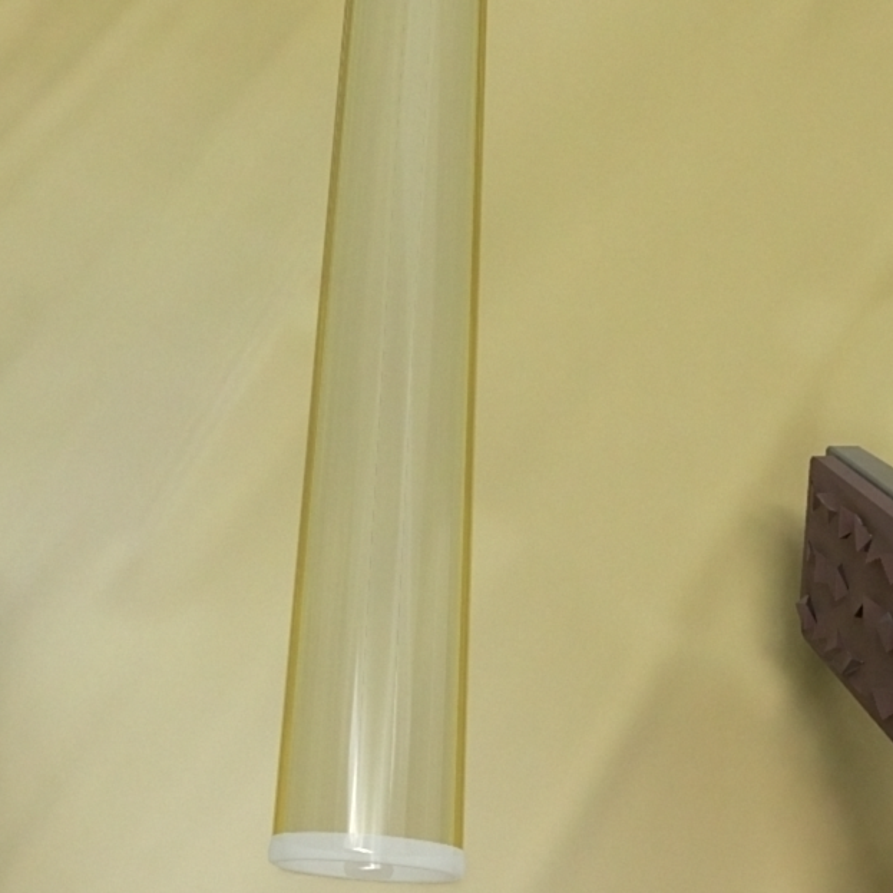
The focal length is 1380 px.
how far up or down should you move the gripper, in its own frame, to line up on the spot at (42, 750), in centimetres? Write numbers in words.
Down three centimetres
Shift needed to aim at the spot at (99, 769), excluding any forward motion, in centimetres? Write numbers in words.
Left three centimetres; down three centimetres
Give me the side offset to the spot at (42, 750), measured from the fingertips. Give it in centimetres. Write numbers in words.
Left three centimetres
